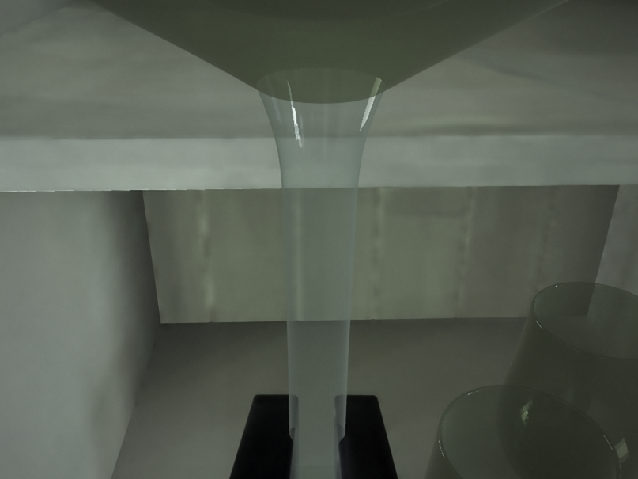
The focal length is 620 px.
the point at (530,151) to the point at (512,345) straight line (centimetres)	36.7
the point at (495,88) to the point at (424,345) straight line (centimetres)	33.0
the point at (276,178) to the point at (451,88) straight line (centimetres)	6.2
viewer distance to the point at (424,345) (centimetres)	47.4
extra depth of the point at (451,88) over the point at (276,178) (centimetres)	3.2
